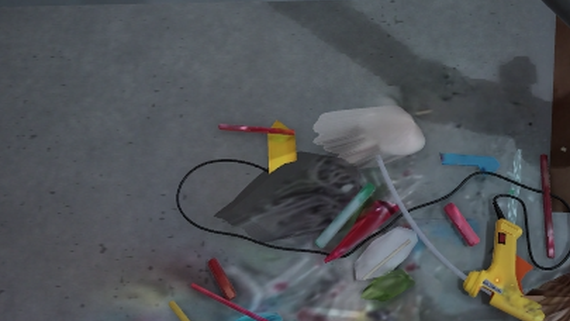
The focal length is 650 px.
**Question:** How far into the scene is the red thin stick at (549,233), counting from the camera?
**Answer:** Somewhere near 82.8 centimetres.

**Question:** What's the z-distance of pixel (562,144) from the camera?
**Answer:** 87.1 centimetres or so.

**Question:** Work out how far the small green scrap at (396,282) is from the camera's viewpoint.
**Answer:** I'd say 82.9 centimetres.

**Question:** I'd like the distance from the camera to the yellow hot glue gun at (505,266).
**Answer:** Looks like 80.9 centimetres.

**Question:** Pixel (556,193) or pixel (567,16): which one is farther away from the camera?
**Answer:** Pixel (556,193), it's more distant.

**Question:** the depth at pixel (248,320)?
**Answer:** Estimated at 84.8 centimetres.

